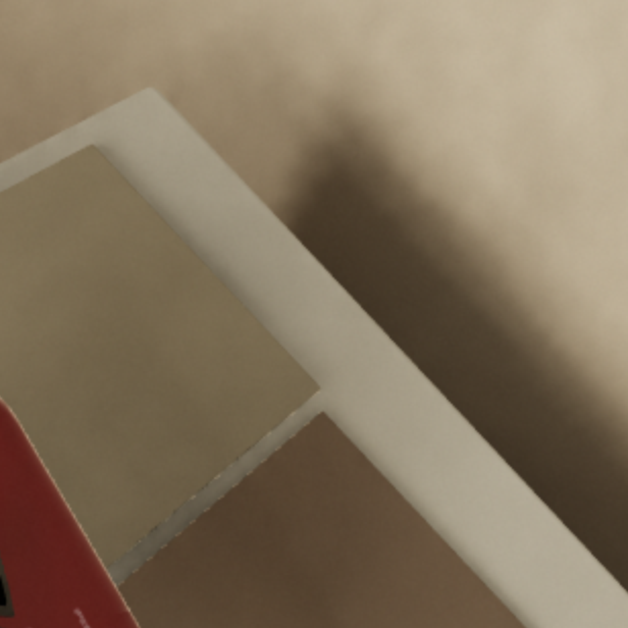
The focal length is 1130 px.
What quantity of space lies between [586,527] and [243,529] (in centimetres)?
51.2

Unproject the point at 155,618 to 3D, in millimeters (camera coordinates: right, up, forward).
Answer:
(-81, -155, 570)

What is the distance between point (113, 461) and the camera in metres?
0.60

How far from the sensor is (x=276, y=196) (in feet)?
3.54

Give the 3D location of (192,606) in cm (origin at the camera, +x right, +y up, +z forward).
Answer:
(-6.3, -15.2, 58.0)

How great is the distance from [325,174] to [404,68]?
0.495ft

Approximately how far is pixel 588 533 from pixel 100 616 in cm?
68.2

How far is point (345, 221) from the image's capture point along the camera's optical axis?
1033mm

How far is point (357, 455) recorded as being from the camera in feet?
2.17

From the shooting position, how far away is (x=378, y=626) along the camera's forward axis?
2.008ft

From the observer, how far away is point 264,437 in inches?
25.42

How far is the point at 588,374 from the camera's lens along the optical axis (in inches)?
36.53

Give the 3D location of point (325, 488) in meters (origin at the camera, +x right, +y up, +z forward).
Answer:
(0.006, -0.100, 0.643)

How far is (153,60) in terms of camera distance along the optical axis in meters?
1.10

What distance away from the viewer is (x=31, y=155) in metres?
0.69
